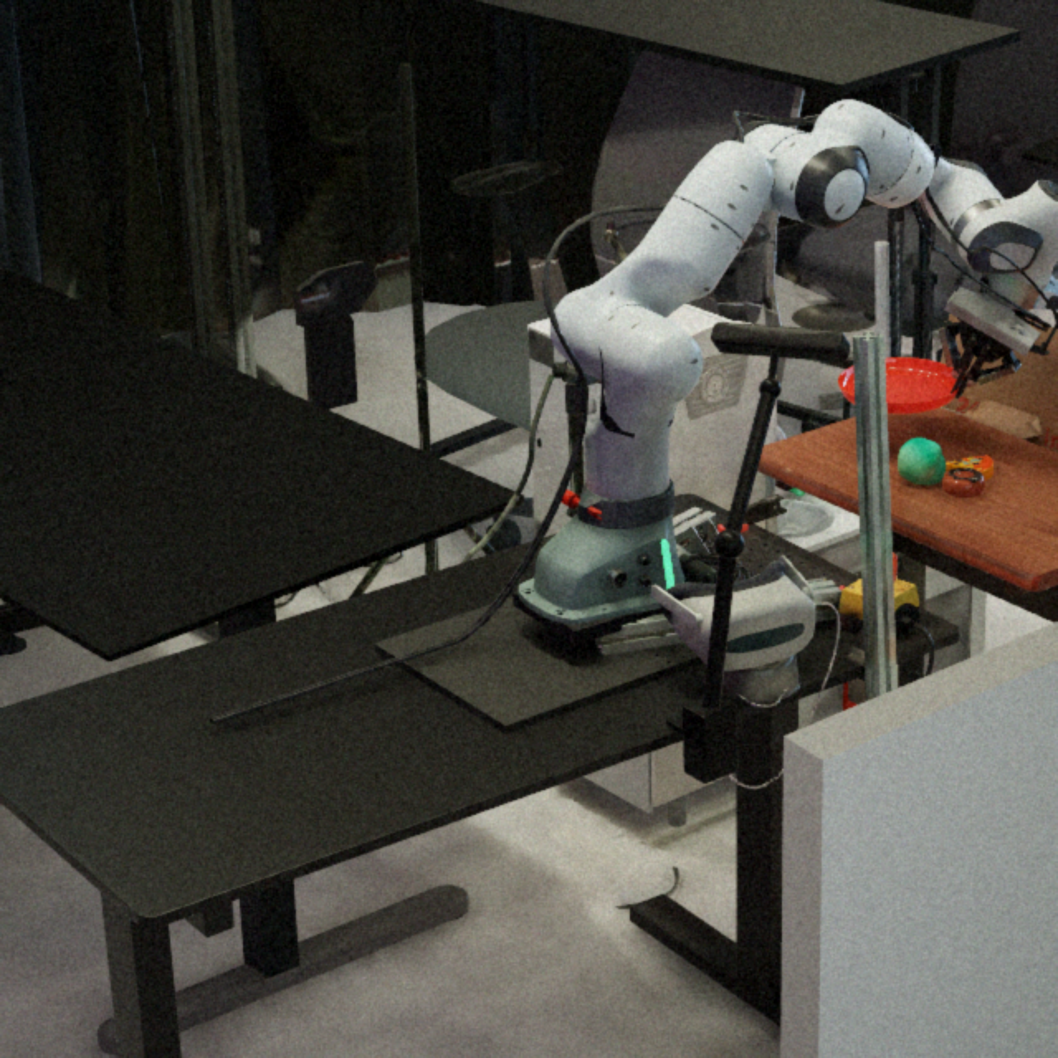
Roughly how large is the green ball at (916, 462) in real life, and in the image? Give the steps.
Real size ~ 6.8 cm
Endpoints: (898, 462), (945, 462)
Size in pixels = 945 - 898 = 47 px
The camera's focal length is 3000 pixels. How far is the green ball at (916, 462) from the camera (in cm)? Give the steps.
Distance = focal length * real size / size in pixels = 3000 * 6.8 / 47 = 434.0 cm
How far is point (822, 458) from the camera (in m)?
4.411
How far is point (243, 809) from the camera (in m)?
3.596
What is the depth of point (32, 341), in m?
5.084
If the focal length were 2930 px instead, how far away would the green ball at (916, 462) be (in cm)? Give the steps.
Distance = focal length * real size / size in pixels = 2930 * 6.8 / 47 = 423.9 cm
